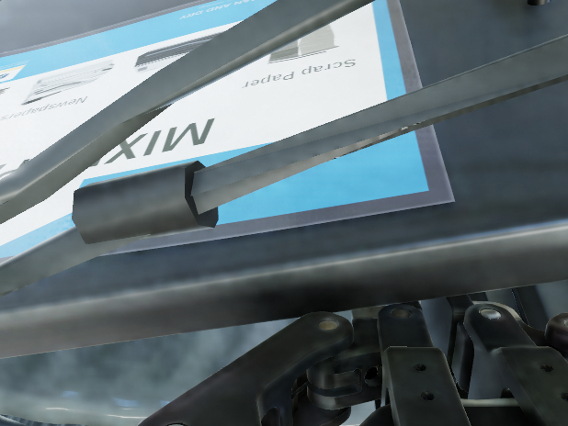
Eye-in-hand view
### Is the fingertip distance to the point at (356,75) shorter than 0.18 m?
Yes.

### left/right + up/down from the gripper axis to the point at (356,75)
Left 0.018 m / up 0.065 m.

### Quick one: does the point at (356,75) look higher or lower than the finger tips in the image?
Higher.

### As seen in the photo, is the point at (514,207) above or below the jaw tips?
Above.

